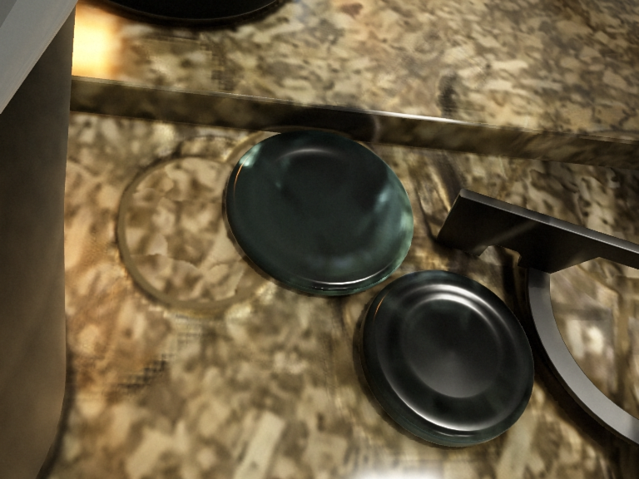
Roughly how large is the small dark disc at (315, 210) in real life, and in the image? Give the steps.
Actual size ≈ 8.8 cm
Endpoints: (233, 169), (405, 255)
Size in pixels = √((405 - 233)² + (255 - 169)²) = 192 px
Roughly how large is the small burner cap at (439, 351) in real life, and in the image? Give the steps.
Actual size ≈ 7.6 cm
Endpoints: (379, 291), (512, 424)
Size in pixels = √((512 - 379)² + (424 - 291)²) = 188 px
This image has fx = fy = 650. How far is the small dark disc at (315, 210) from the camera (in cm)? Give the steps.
Depth = focal length · actual size / size in pixels = 650 · 8.8 / 192 = 29.8 cm
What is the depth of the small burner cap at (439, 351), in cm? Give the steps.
Depth = focal length · actual size / size in pixels = 650 · 7.6 / 188 = 26.3 cm
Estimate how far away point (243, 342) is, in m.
0.26
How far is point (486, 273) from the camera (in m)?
0.31
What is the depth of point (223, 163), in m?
0.31
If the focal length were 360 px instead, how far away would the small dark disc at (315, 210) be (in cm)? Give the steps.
Depth = focal length · actual size / size in pixels = 360 · 8.8 / 192 = 16.5 cm
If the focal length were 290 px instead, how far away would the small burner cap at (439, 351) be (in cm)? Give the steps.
Depth = focal length · actual size / size in pixels = 290 · 7.6 / 188 = 11.7 cm
